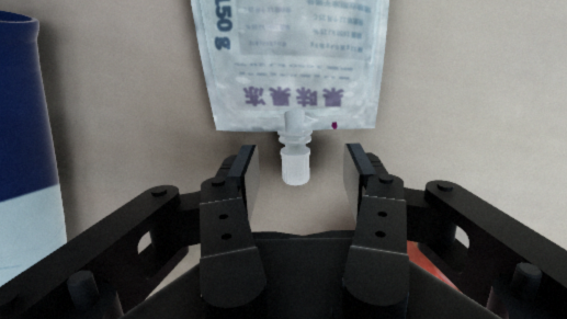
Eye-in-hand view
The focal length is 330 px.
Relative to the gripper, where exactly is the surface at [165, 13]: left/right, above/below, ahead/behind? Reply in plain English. You'd move 0.061 metres left, 0.067 metres up and 0.020 metres forward.
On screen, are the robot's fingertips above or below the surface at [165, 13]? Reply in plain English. The robot's fingertips appear below the surface at [165, 13] in the image.
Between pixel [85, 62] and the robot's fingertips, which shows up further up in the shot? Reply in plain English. In the shot, pixel [85, 62] appears further up.
